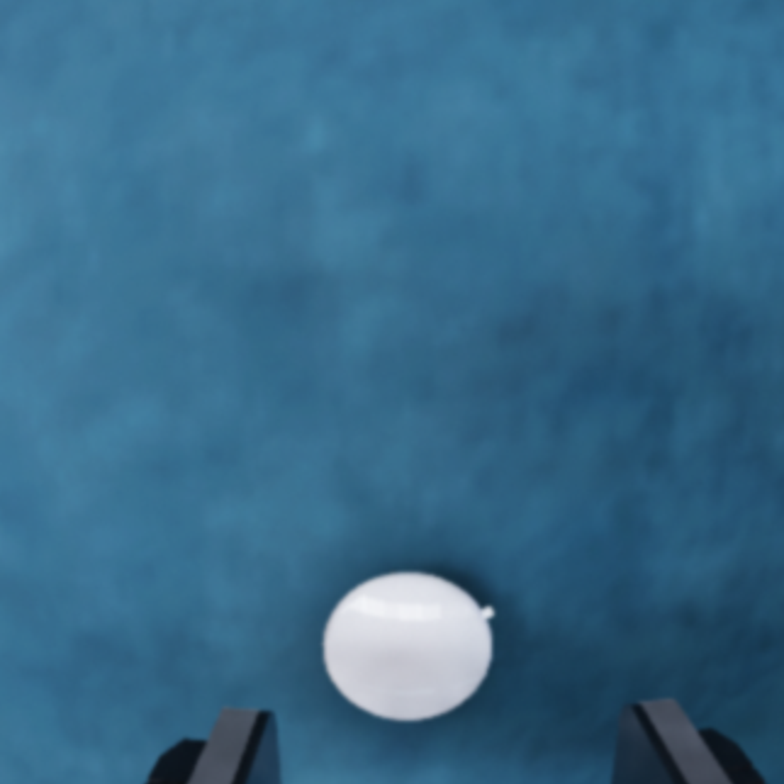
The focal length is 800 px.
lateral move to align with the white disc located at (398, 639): left 0.7 centimetres
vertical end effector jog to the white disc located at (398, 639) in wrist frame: up 0.7 centimetres
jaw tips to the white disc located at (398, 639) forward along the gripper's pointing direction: 3.2 centimetres
